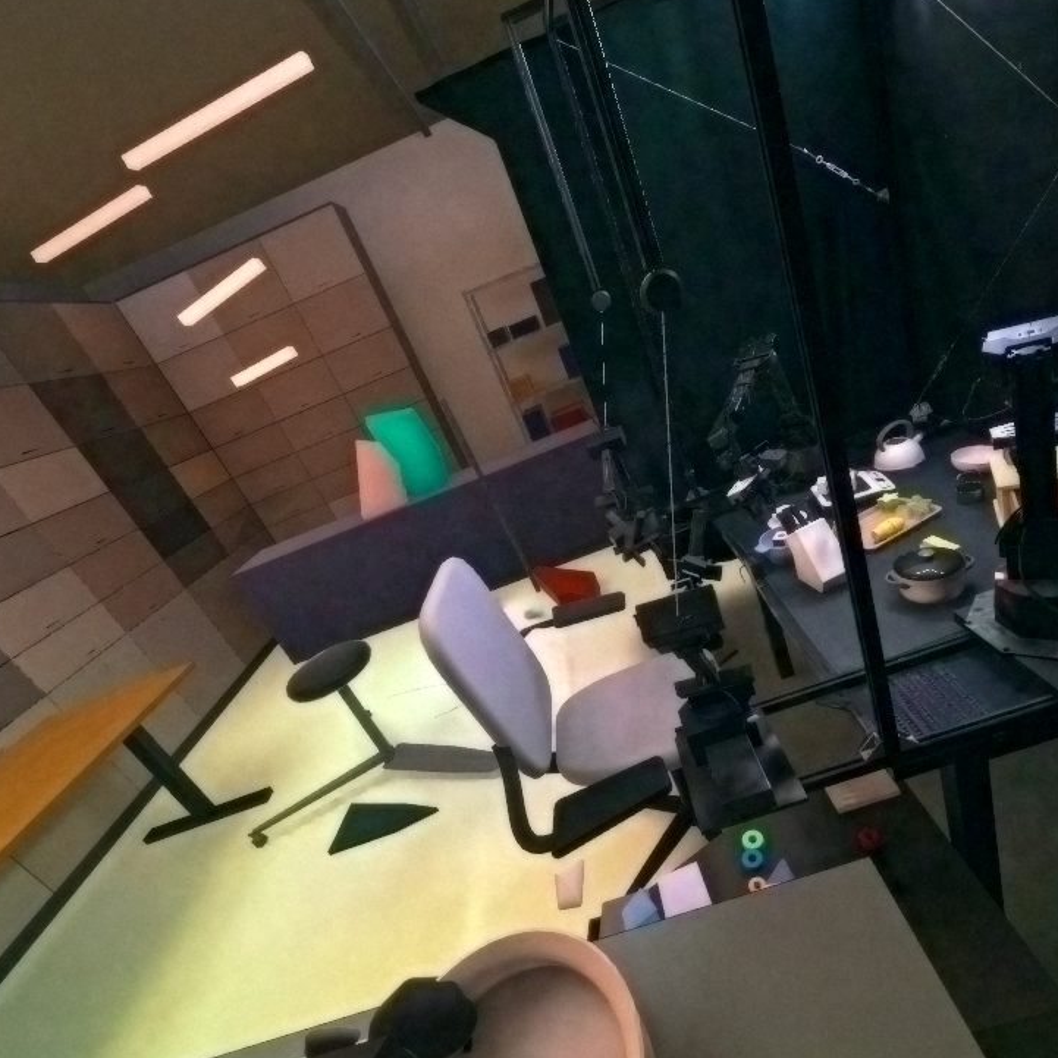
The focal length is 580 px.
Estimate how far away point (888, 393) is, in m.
1.806
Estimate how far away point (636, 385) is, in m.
1.782
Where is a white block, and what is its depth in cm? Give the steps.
Location: (819, 545)
Edges: (802, 528), (832, 588)
Size in the image = sqrt((832 - 802)^2 + (588 - 528)^2) = 67 px
Physical size ≈ 14.0 cm
Depth = focal length * physical size / size in the image = 580 * 14.0 / 67 = 121.2 cm
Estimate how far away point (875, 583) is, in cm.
118.1
